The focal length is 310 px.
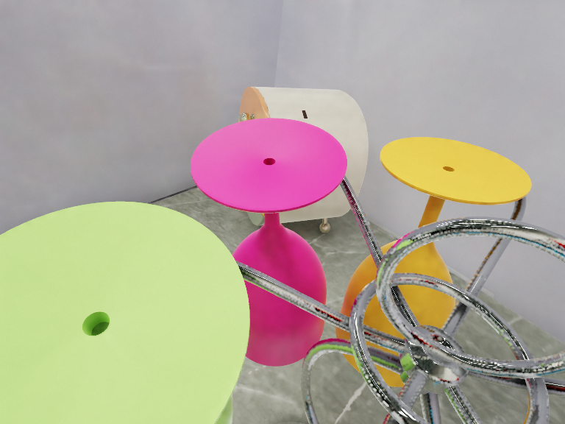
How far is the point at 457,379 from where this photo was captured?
3.68 inches

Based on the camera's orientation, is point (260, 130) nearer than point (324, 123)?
Yes

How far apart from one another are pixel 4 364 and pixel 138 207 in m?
0.05

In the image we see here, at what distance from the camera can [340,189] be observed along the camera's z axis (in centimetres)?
51.8

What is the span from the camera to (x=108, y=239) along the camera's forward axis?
0.293ft

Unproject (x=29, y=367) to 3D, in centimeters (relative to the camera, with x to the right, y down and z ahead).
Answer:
(-5.5, 3.4, 6.7)

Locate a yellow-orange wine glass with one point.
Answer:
(499, 177)

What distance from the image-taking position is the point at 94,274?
3.26 inches

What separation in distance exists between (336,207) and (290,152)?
407mm

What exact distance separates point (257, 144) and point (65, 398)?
0.13 m

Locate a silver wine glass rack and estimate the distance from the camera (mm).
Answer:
[424, 355], 97 mm

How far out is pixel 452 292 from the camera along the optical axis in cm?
11.6

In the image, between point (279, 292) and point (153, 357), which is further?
point (279, 292)

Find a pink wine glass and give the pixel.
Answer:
(247,153)

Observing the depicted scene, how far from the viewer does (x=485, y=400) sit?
1.341 feet

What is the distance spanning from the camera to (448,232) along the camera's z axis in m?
0.07

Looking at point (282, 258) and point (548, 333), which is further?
point (548, 333)

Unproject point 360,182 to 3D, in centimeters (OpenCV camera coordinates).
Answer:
(13.2, -4.9, 52.3)

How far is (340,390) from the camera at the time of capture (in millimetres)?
395
